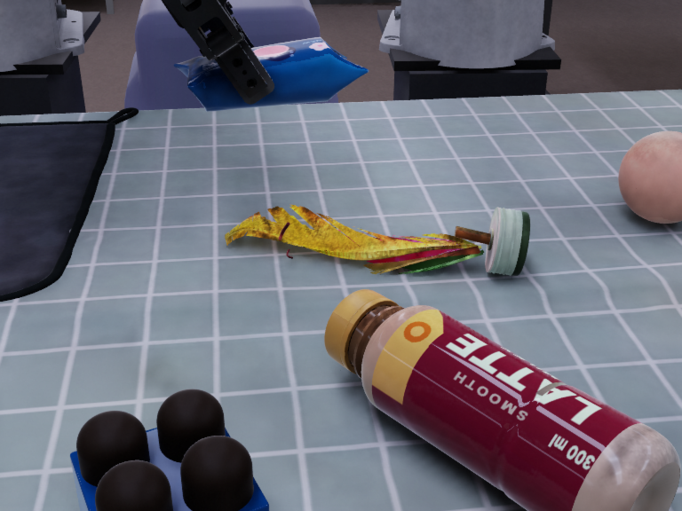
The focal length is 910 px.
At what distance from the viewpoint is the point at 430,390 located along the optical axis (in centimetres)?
39.3

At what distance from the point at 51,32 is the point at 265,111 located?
0.269 meters

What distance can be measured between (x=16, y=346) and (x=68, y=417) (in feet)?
0.235

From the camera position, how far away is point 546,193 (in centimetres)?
66.3

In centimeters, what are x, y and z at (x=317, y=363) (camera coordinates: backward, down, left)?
(-48.0, 5.7, 1.2)

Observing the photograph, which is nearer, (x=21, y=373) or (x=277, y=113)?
(x=21, y=373)

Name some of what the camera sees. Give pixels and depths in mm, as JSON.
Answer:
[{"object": "red coffee bottle", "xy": [572, 467], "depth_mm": 346}]

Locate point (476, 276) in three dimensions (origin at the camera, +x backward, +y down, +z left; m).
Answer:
(-0.557, 0.013, -0.083)

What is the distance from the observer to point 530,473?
357 millimetres

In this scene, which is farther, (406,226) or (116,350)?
(406,226)

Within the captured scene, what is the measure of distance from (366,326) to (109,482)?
0.505 ft

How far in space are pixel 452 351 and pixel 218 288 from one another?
0.187 meters

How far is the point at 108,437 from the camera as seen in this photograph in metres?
0.340

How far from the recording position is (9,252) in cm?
57.8

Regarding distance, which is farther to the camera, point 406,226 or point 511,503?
point 406,226

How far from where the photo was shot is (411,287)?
54.4 centimetres

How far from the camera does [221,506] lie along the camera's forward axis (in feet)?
1.082

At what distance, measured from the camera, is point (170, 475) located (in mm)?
351
